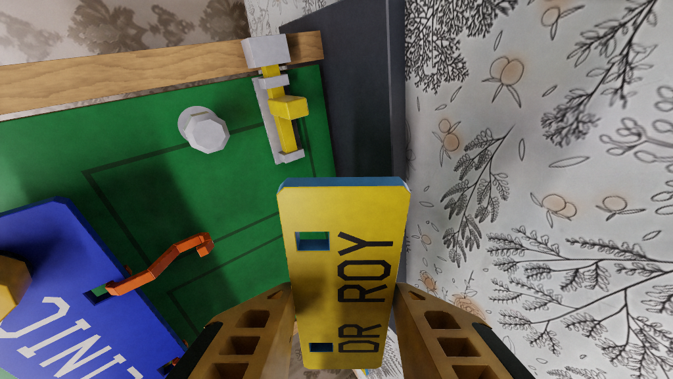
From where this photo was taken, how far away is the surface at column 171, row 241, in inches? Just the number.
7.2
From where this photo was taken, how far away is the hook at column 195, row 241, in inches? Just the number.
6.2
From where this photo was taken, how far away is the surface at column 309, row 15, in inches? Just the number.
7.8
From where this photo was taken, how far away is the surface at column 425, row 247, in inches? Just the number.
8.4
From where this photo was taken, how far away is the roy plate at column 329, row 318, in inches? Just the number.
4.7
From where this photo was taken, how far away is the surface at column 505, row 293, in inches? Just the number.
6.5
